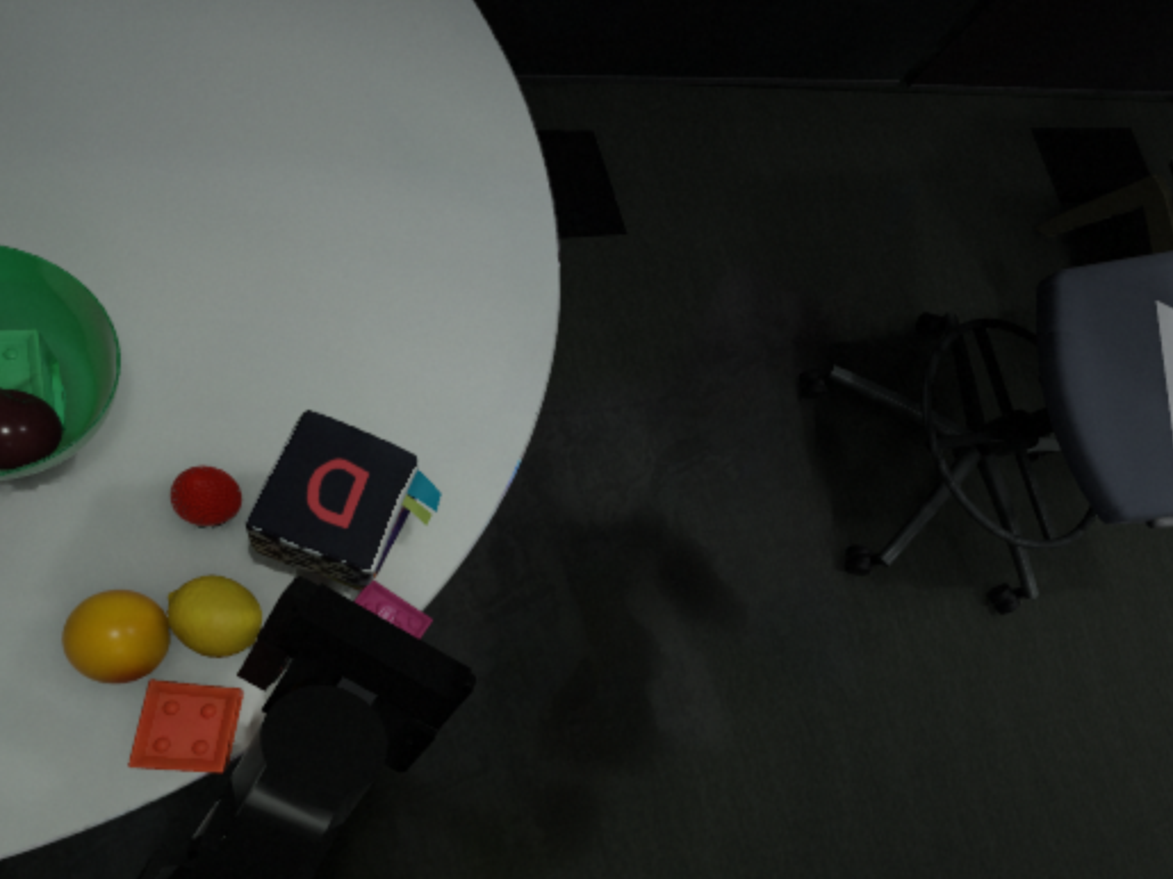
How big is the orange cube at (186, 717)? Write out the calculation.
Physical span ≈ 5.5 cm
Edges: (181, 771), (190, 683)
Span in the image = √((190 - 181)² + (771 - 683)²) = 88 px
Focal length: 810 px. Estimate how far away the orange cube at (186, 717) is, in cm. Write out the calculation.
Distance from the camera = focal length · physical span / span in the image = 810 · 5.5 / 88 = 50.6 cm
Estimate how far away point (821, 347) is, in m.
1.85
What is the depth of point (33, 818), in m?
0.52
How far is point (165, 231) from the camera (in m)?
0.63
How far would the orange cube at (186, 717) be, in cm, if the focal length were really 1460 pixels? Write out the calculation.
Distance from the camera = focal length · physical span / span in the image = 1460 · 5.5 / 88 = 91.2 cm
